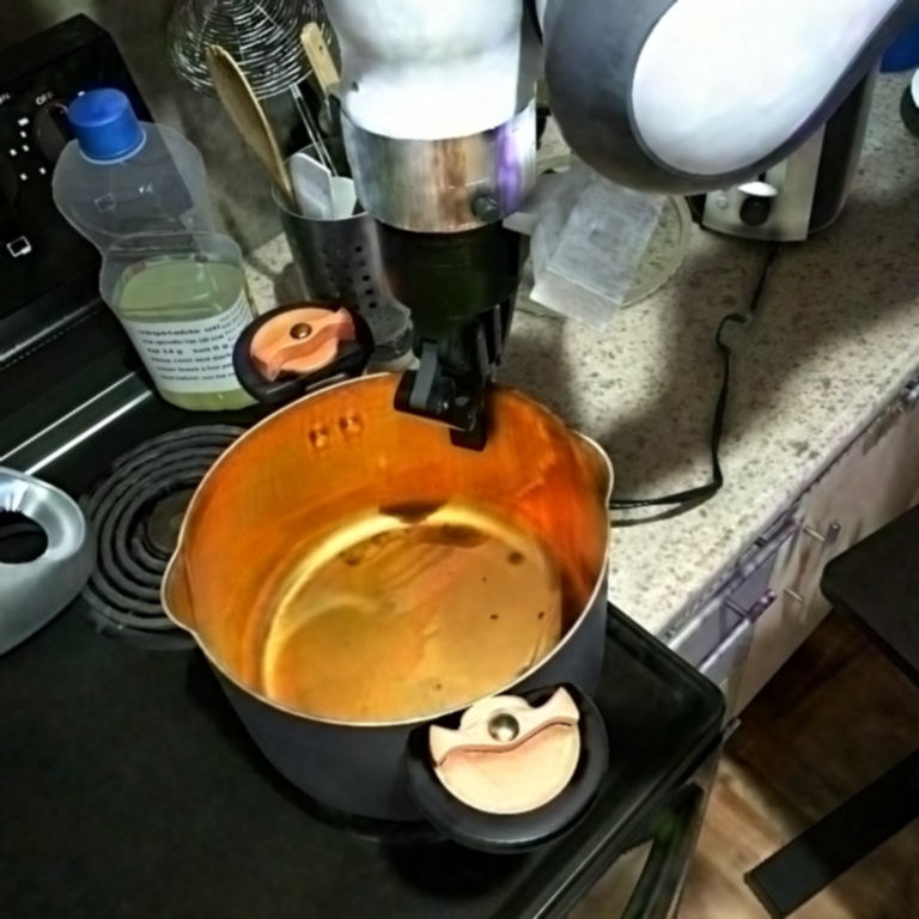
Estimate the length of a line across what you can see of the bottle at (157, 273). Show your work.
Real span ≈ 10.7 cm
Edges: (101, 297), (235, 242)
Span in the image = sqrt((235 - 101)^2 + (297 - 242)^2) = 145 px
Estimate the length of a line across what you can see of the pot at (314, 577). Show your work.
Real span ≈ 23.2 cm
Edges: (186, 509), (604, 638)
Span in the image = sqrt((604 - 186)^2 + (638 - 509)^2) = 437 px
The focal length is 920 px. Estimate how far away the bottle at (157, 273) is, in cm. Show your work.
Depth = focal length * real span / span in the image = 920 * 10.7 / 145 = 67.9 cm
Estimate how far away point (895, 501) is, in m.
1.31
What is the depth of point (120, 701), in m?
0.63
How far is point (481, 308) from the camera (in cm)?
45.8
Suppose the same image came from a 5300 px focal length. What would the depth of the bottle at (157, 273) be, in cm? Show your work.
Depth = focal length * real span / span in the image = 5300 * 10.7 / 145 = 391.1 cm
